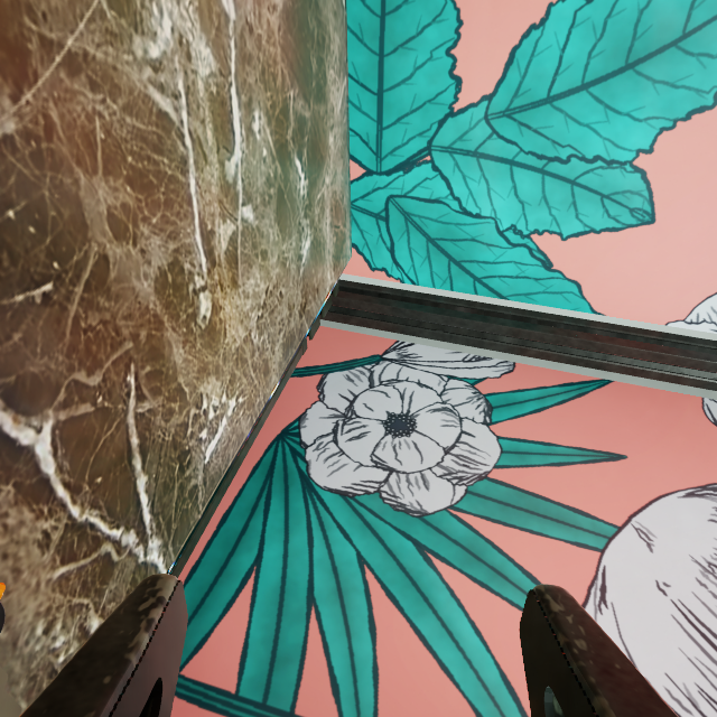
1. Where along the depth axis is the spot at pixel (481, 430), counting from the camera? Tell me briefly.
The camera sees the spot at pixel (481, 430) at a depth of 0.475 m.
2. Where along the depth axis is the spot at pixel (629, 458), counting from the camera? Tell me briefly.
The camera sees the spot at pixel (629, 458) at a depth of 0.454 m.
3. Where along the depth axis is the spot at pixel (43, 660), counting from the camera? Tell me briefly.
The camera sees the spot at pixel (43, 660) at a depth of 0.210 m.
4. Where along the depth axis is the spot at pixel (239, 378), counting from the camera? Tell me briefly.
The camera sees the spot at pixel (239, 378) at a depth of 0.326 m.
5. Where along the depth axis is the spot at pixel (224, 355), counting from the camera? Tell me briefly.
The camera sees the spot at pixel (224, 355) at a depth of 0.304 m.
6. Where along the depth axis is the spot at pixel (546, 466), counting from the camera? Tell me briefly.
The camera sees the spot at pixel (546, 466) at a depth of 0.448 m.
